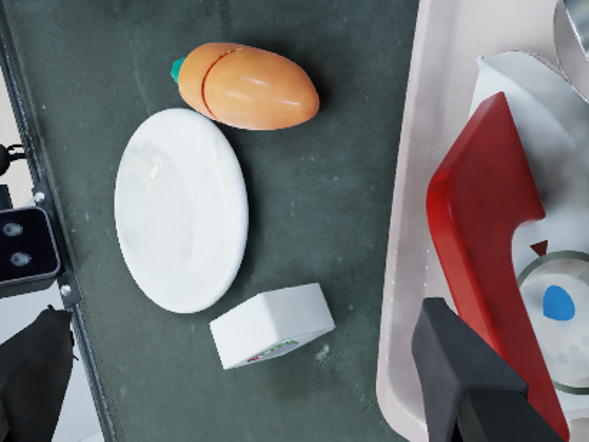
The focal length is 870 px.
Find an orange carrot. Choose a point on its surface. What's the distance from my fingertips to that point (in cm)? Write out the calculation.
Where the fingertips would meet: at (244, 319), depth ≈ 16.0 cm
Orange carrot: at (202, 56), depth ≈ 37.3 cm
Ahead = object depth − fingertip depth = 37.3 − 16.0 = 21.3 cm
Right of the fingertips ≈ -3.8 cm
Down from the fingertips ≈ -8.0 cm
Distance = √(ahead² + right² + down²) = √(21.3² + (-3.8)² + (-8.0)²) = 23.1 cm
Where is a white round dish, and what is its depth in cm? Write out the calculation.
Position in the image: (173, 253)
Edges: (181, 109), (181, 312)
Size in pixels = 312 − 109 = 203 px
Actual size ≈ 9.9 cm
Distance from the camera = focal length × actual size / size in pixels = 870 × 9.9 / 203 = 42.4 cm
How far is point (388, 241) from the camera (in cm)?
35.0
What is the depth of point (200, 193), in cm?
42.3
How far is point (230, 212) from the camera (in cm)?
40.3
